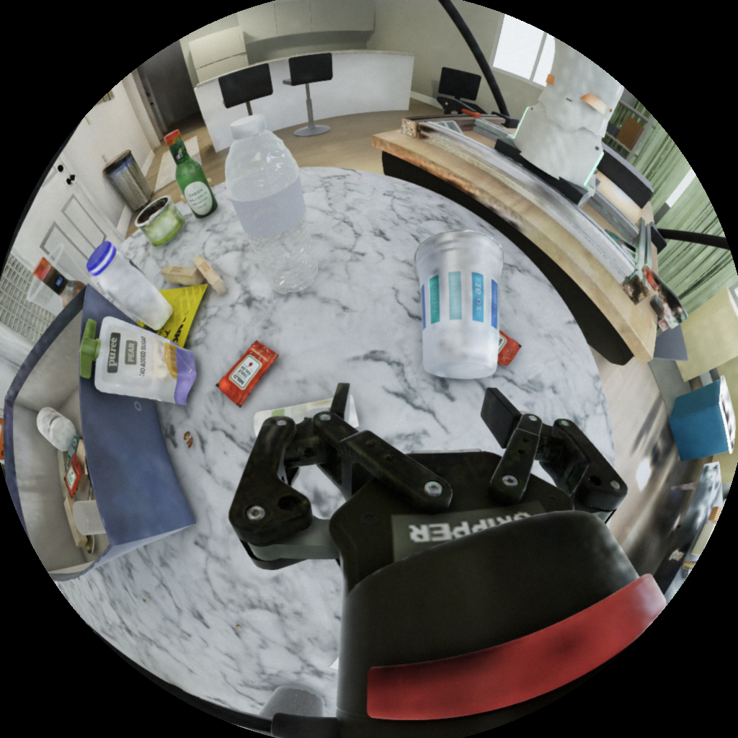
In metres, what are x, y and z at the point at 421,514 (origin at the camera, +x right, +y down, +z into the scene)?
(0.015, 0.041, 0.066)

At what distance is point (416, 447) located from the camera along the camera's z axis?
23.4 cm

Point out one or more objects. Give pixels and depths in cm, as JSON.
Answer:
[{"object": "cup", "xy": [468, 266], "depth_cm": 20.5}, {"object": "clear plastic water bottle", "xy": [284, 265], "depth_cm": 23.9}, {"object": "white bottle", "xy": [133, 293], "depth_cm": 19.8}]

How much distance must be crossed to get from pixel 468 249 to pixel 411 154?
0.308 meters

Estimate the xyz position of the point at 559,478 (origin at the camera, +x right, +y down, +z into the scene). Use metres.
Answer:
(0.093, 0.054, 0.096)

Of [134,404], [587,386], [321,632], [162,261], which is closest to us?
[321,632]

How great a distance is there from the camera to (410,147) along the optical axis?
1.144ft

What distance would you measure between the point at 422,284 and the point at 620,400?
1628mm

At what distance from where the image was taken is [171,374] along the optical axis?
0.212 m

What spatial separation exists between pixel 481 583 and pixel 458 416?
229 mm

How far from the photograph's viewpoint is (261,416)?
0.210 metres

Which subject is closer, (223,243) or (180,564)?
(180,564)

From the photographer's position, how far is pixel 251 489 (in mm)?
67

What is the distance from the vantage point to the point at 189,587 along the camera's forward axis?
0.169m

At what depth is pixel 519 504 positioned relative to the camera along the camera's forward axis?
0.215ft

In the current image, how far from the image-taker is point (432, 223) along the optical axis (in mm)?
337

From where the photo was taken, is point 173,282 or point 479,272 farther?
point 173,282

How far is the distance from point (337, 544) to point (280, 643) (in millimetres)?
273
